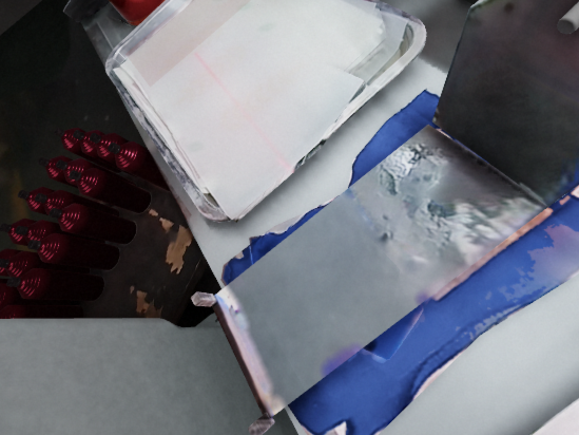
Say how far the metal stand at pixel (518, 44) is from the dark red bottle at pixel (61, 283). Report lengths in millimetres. 996
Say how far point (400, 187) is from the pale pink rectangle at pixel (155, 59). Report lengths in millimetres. 328
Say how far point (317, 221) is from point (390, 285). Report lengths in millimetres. 70
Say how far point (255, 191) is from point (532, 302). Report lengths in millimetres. 205
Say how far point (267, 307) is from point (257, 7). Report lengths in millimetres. 326
